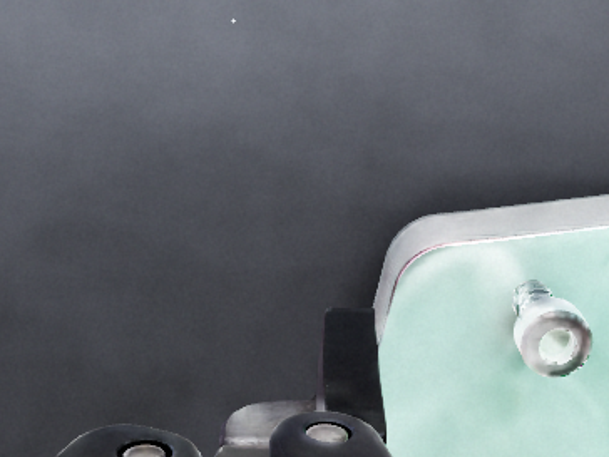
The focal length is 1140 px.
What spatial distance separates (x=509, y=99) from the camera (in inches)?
8.79

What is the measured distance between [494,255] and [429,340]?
0.020 meters

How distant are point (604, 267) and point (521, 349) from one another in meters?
0.031

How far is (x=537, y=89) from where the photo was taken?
8.77 inches

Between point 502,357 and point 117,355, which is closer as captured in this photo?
point 502,357

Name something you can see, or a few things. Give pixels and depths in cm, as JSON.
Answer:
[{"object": "bolt", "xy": [554, 328], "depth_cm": 18.9}]

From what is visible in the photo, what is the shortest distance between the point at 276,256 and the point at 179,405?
0.039 m

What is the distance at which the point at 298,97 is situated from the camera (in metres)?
0.223

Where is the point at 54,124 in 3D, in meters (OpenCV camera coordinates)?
(-0.049, -0.020, 0.225)

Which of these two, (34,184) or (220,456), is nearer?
(220,456)

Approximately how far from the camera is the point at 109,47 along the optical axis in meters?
0.221

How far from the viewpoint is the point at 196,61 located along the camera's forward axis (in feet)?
0.726

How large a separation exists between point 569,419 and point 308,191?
6.8cm

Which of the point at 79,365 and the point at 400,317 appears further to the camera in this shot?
the point at 79,365

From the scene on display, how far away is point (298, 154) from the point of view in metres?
0.226

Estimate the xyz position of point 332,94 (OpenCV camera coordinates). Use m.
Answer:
(0.005, -0.026, 0.223)

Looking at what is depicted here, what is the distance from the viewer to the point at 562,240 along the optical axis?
20.9 centimetres

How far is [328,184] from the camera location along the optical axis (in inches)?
8.98
